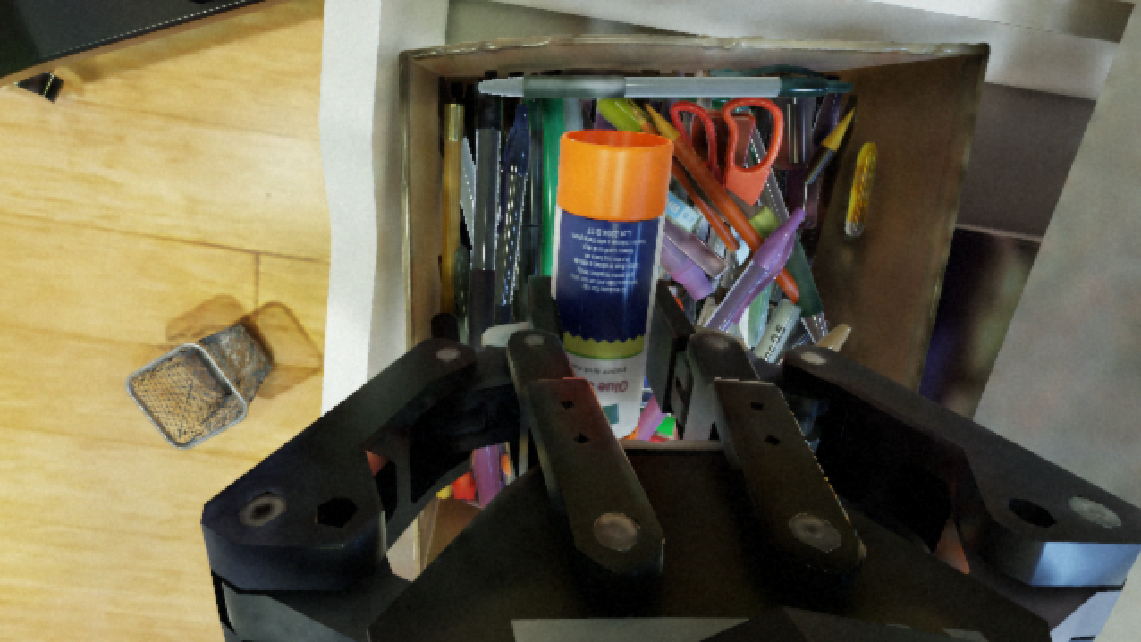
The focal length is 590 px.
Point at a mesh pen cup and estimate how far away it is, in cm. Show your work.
Position in the image: (242, 356)
Opposite edges: (180, 344), (228, 428)
Apparent size = sqrt((228 - 180)^2 + (428 - 344)^2) = 97 px
Actual size: about 10.0 cm
Distance = focal length * actual size / apparent size = 590 * 10.0 / 97 = 60.8 cm
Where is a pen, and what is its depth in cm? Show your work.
Position in the image: (574, 84)
Opposite edges: (473, 92), (836, 80)
Apparent size = sqrt((836 - 473)^2 + (92 - 80)^2) = 363 px
Actual size: about 13.9 cm
Distance = focal length * actual size / apparent size = 590 * 13.9 / 363 = 22.6 cm
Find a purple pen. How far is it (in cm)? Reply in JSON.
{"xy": [782, 247], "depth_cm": 24.8}
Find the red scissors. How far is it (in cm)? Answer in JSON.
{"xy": [744, 177], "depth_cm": 25.5}
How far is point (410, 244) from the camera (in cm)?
21.4
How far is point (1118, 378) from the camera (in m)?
0.154
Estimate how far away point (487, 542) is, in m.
0.080
